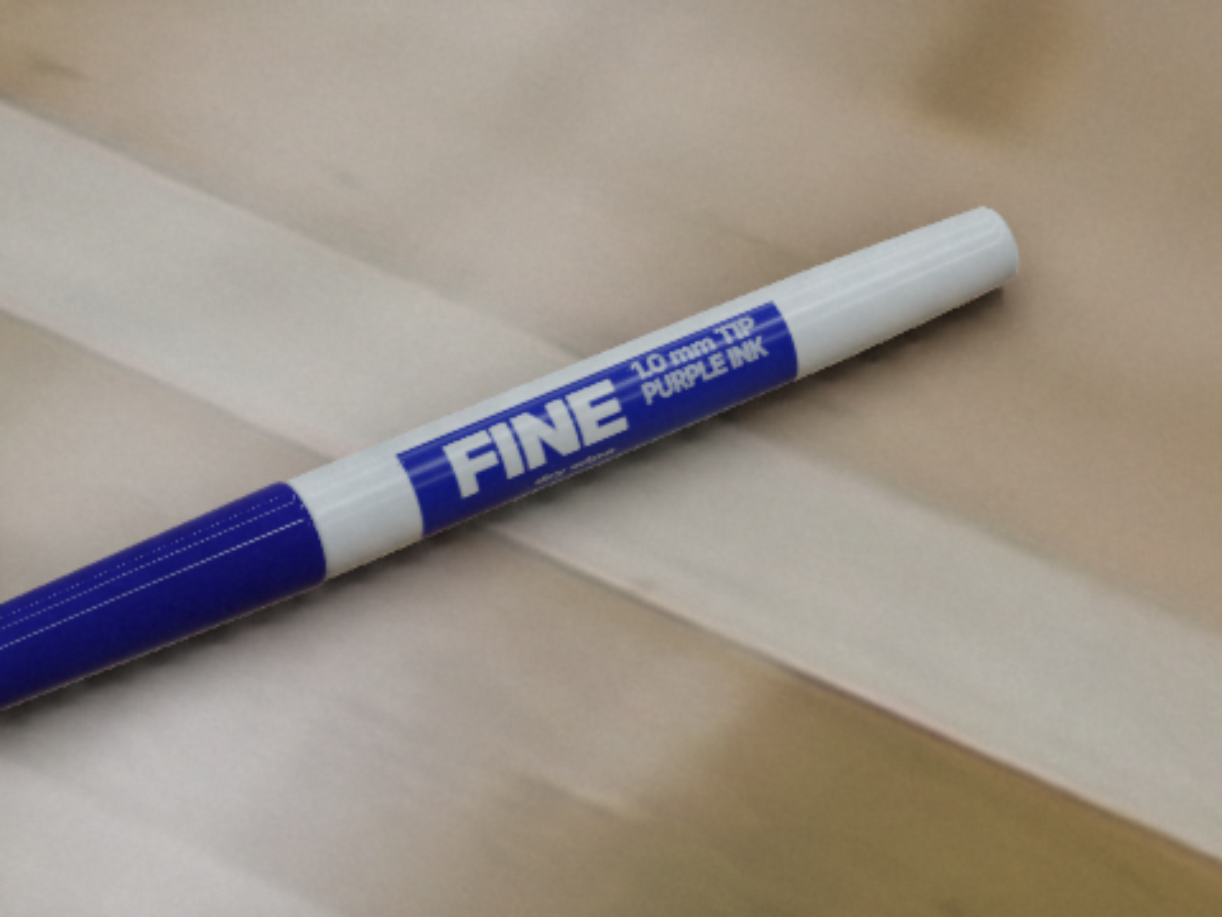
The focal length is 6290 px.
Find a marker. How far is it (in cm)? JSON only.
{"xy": [548, 419], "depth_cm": 68.9}
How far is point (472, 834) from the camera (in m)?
0.669
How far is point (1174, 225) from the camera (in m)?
0.726
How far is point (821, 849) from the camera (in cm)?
67.0
